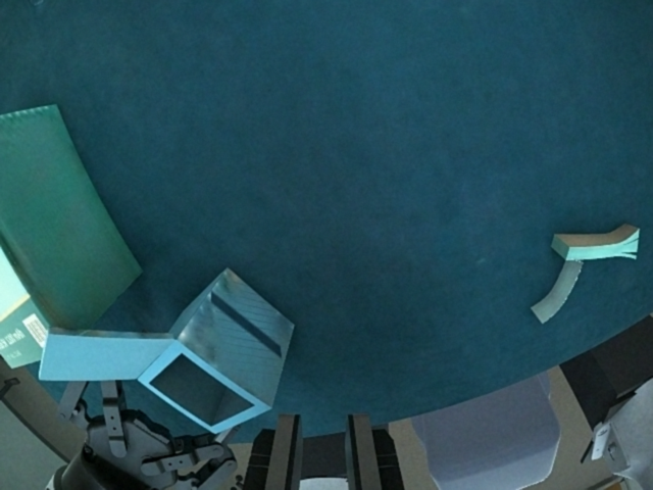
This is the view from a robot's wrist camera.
The depth at the small light blue box at x=224, y=343 is eighteen centimetres.
The fingertips would come level with the flared strip at x=570, y=243 after a forward move of ten centimetres.
The lateral and vertical move bringing the gripper in line with the flared strip at x=570, y=243 is seventeen centimetres to the right and three centimetres up.
In the wrist camera image, pointing straight at point x=60, y=119 requires the gripper to move up.
